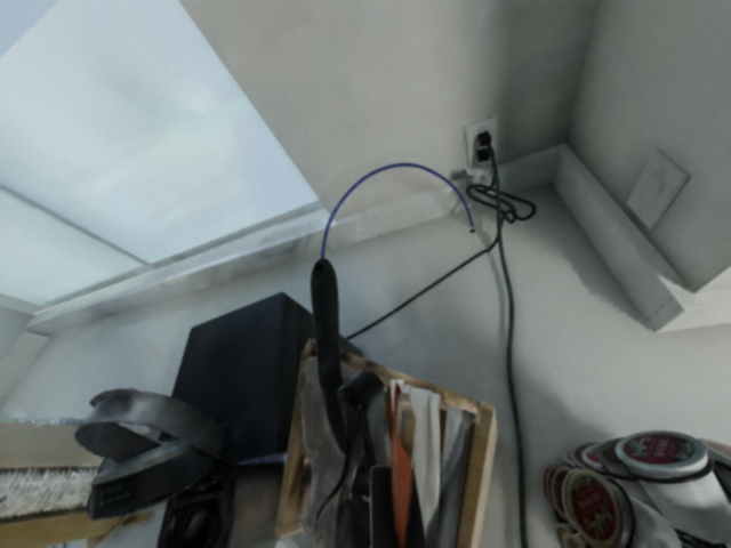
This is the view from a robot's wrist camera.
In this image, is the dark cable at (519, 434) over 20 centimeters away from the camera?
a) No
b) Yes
b) Yes
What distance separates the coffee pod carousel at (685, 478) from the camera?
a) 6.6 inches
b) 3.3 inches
a) 6.6 inches
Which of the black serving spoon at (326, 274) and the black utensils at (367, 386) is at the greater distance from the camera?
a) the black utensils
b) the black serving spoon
b) the black serving spoon
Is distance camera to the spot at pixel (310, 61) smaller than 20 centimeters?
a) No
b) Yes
a) No
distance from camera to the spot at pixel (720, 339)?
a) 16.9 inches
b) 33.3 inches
a) 16.9 inches
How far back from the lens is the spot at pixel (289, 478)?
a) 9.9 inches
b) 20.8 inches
a) 9.9 inches
